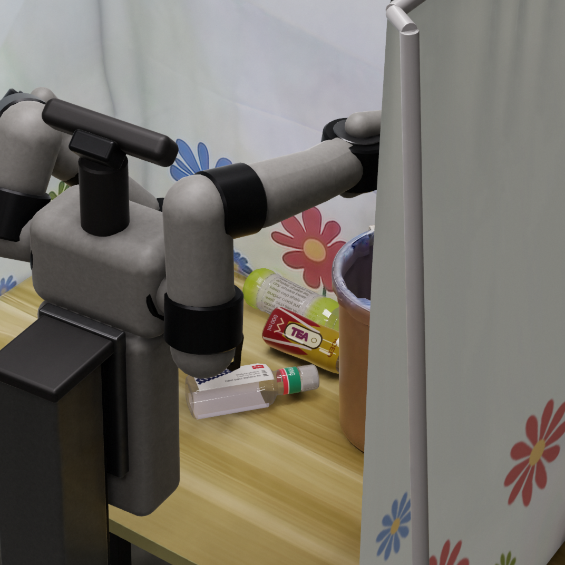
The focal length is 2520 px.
### Taking the spot at pixel (239,230) as the closer one, how much farther is the clear water bottle at (250,380)?
0.75 metres behind.

### Tell me how far into the scene the spot at pixel (327,42) sits, measured from the camera.
Roughly 3.70 metres from the viewpoint.

### Is the spot at pixel (311,281) farther from the camera than the spot at pixel (469,513), or is it the other way around?
That would be the spot at pixel (311,281).

